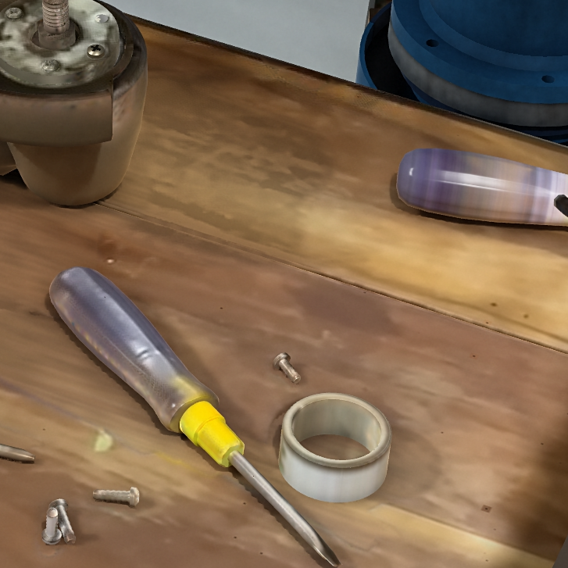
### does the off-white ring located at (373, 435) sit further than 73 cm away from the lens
Yes.

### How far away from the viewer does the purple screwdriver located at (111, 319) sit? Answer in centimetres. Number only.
103.1

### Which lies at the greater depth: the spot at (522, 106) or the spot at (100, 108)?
spot at (522, 106)

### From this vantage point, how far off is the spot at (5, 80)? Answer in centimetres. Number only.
106.3

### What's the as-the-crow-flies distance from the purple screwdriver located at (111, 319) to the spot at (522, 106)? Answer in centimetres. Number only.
39.0

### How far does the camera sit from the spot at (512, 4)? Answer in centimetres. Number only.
134.7

